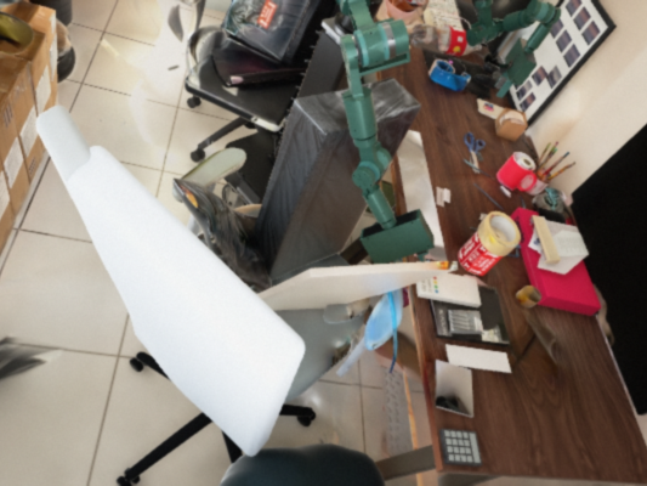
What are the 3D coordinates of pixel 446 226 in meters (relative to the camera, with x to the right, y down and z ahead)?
(0.354, -0.047, 1.516)

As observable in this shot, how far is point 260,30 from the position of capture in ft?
7.553

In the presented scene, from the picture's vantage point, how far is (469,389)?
1.197m

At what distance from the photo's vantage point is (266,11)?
2259 mm

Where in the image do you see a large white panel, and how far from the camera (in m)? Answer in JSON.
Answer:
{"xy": [164, 260], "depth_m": 0.774}

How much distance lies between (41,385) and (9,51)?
1.151 metres

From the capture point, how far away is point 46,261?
196.9cm

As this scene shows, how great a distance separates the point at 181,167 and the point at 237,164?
3.464 ft

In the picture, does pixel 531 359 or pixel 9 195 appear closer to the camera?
pixel 531 359

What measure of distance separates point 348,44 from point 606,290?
1015 mm

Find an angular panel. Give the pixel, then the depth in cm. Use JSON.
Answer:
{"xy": [318, 290], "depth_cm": 118.8}

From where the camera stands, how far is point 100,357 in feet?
5.994

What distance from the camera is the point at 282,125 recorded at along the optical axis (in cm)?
221.3

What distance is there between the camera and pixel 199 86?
7.053 feet

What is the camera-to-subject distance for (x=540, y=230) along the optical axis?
151.4 centimetres

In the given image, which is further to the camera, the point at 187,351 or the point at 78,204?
the point at 187,351

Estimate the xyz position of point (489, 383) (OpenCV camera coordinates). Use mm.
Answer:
(392, 331, 1237)

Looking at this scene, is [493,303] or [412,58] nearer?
[493,303]

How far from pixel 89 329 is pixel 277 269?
2.666 ft
